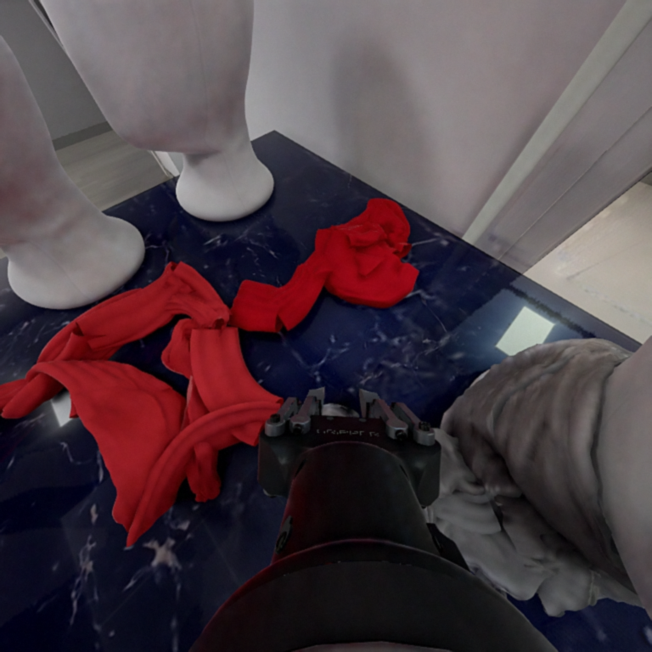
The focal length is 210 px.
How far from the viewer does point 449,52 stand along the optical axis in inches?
9.01

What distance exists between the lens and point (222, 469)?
204 mm

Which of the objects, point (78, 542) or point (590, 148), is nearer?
point (78, 542)

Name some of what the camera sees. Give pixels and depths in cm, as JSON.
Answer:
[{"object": "bright red scarf", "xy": [357, 246], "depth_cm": 27.5}]

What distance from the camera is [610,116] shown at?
0.311 m

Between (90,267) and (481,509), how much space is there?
0.475 metres

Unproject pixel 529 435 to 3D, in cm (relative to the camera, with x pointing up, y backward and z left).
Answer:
(-6.7, -13.0, -12.4)

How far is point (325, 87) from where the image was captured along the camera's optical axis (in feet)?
1.154

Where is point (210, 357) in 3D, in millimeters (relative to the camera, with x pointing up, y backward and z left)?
(-32, -215, 117)

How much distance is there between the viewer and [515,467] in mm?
136

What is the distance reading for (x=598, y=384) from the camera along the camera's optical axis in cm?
12.6

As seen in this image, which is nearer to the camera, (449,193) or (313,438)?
(313,438)

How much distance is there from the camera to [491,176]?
26.9 centimetres

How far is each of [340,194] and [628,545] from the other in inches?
17.42

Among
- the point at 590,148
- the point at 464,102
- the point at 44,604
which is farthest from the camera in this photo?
the point at 590,148

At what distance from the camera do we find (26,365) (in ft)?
0.831

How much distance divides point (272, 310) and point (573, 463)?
0.251 meters

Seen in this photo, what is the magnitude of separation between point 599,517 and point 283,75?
66.4cm
